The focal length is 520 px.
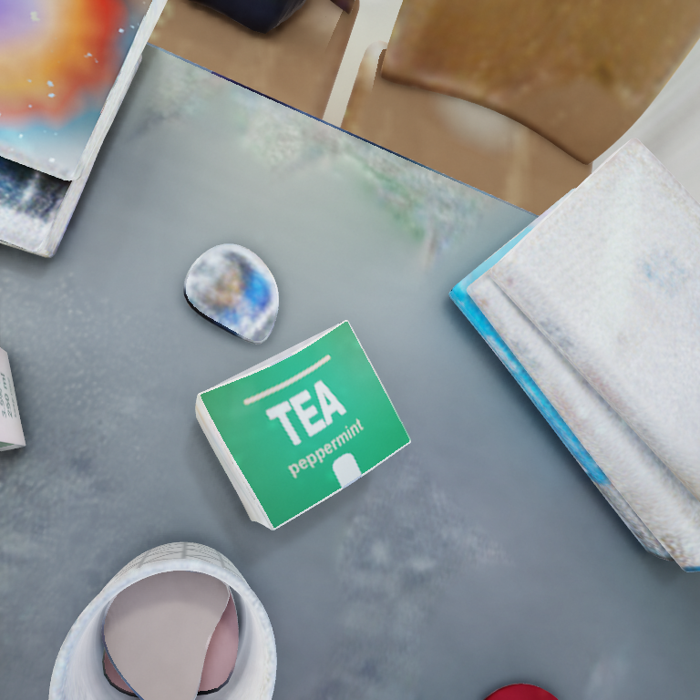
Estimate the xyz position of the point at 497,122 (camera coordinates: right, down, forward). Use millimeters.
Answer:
(244, -376, 856)

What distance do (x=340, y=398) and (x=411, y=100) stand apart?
70.6 cm

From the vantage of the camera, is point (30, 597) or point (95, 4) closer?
point (30, 597)

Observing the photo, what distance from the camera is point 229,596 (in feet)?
0.835

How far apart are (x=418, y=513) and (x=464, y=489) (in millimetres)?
36

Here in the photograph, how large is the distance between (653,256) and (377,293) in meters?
0.181

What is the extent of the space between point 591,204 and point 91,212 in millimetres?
315

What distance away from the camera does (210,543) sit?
287 mm

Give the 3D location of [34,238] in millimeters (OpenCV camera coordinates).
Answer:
(-169, -60, 277)

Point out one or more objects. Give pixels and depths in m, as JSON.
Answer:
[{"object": "green white box", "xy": [273, 459], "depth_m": 0.236}, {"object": "flat teardrop-shaped token", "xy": [220, 278], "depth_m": 0.328}, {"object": "thick white book", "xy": [675, 519], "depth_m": 0.324}]

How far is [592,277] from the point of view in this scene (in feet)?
1.038

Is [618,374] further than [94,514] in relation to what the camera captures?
Yes

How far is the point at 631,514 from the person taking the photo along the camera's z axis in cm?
34.4

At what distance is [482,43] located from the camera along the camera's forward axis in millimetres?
769

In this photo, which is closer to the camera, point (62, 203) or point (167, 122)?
point (62, 203)

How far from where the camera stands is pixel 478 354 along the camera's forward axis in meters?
0.371

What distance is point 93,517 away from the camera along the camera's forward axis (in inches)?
10.81

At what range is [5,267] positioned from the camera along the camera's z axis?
0.969 ft
